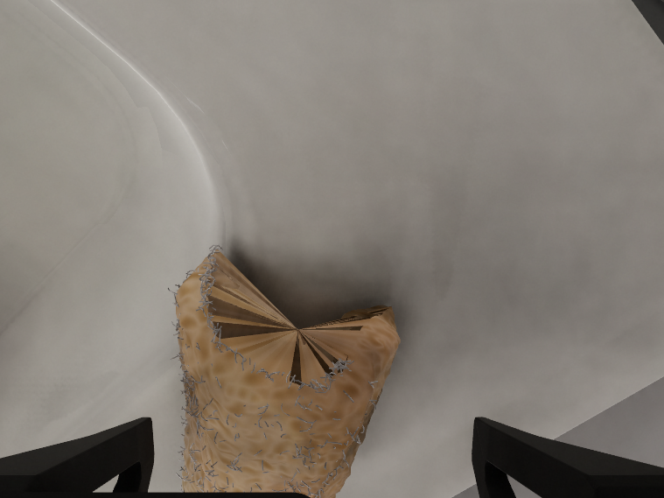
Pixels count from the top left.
<question>Say the depth of point (277, 495).
a: 0.12 m
b: 0.18 m</question>
<answer>a</answer>
<question>What's the distance to point (611, 479) from the camera position?
a: 0.21 m
b: 0.12 m</question>
<answer>b</answer>
<question>Checking: how far is point (541, 317) from my camera right now?
a: 0.22 m
b: 0.43 m</question>
<answer>a</answer>
<question>For point (253, 115) and point (208, 186), whose distance to the camera is larger?
a: point (253, 115)
b: point (208, 186)</question>
<answer>b</answer>
<question>Estimate, in the real 3D scene, the distance from point (351, 87) to point (277, 495).
a: 0.03 m
b: 0.10 m
c: 0.05 m
d: 0.07 m</question>
<answer>b</answer>
<question>depth of point (351, 87)
a: 0.18 m
b: 0.02 m
c: 0.08 m
d: 0.04 m</question>
<answer>a</answer>
<question>How far does point (548, 33) lie from the point of view of this shot?
a: 0.24 m
b: 0.33 m
c: 0.47 m
d: 0.17 m</question>
<answer>d</answer>
